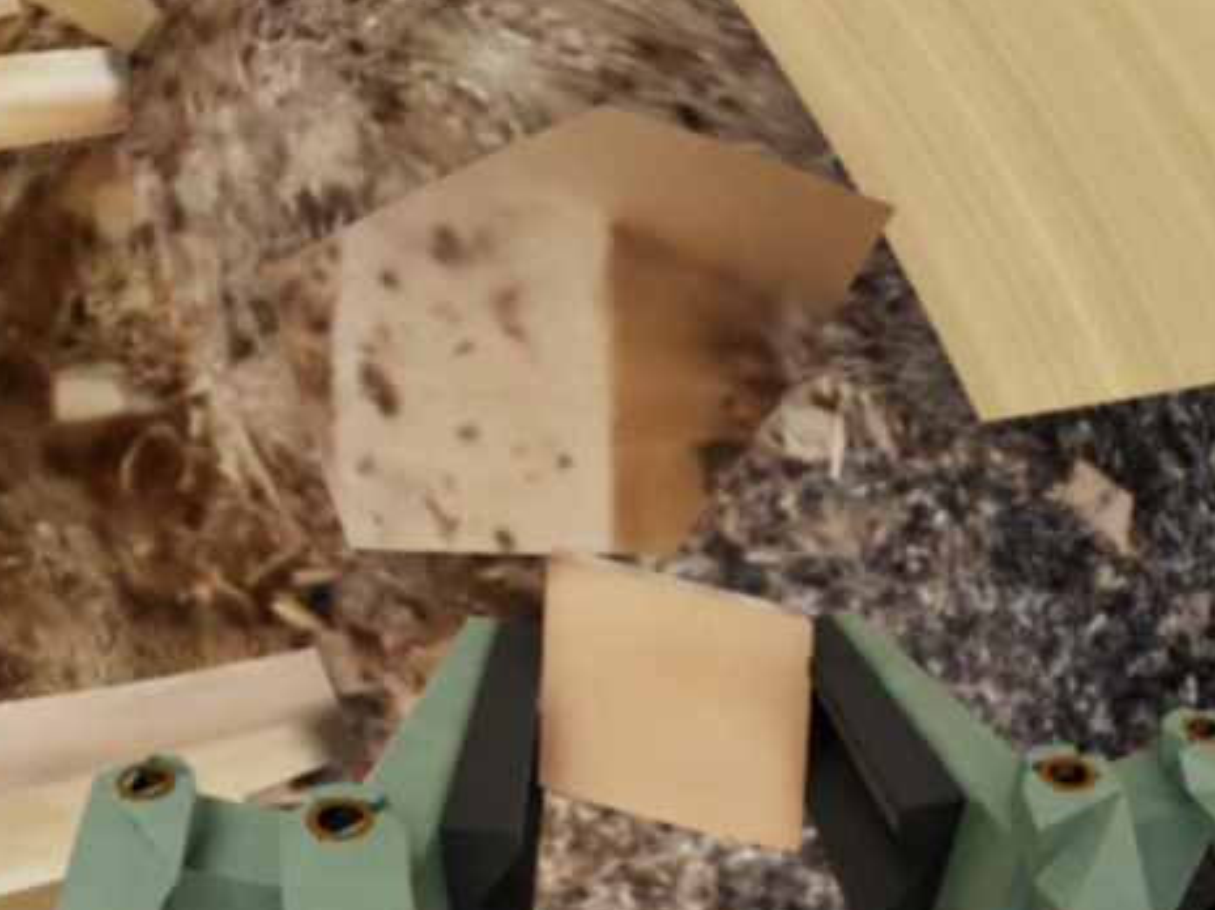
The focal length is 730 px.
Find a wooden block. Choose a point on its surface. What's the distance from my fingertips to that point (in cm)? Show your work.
Where the fingertips would meet: pixel (665, 681), depth ≈ 10.8 cm
Wooden block: pixel (628, 252), depth ≈ 27.4 cm
Forward = object depth - fingertip depth = 27.4 - 10.8 = 16.6 cm
Right of the fingertips ≈ 0.2 cm
Down from the fingertips ≈ -9.2 cm
Distance = √(forward² + right² + down²) = √(16.6² + 0.2² + (-9.2)²) = 19.0 cm
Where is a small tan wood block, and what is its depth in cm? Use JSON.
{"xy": [646, 694], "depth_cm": 9.2}
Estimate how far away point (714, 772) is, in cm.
9.0
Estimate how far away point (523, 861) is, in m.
0.072
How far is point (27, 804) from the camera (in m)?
0.147
